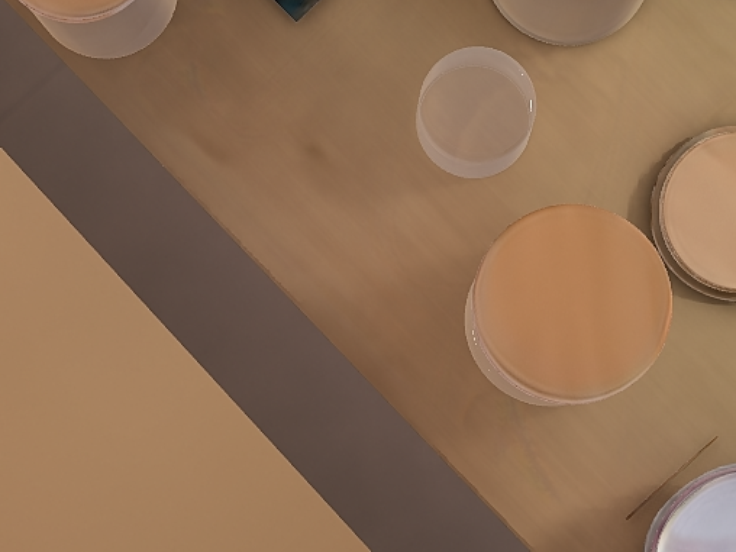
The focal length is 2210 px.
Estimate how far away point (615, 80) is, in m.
1.288
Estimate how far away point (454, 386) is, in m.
1.266
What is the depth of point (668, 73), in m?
1.290
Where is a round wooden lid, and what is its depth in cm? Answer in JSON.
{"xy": [709, 199], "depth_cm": 126.1}
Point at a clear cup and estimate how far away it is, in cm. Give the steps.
Position in the image: (494, 96)
Edges: (420, 96), (531, 128)
Apparent size = √((531 − 420)² + (128 − 96)²) = 116 px
Physical size ≈ 6.4 cm
Distance = focal length × physical size ÷ apparent size = 2210 × 6.4 ÷ 116 = 121.9 cm
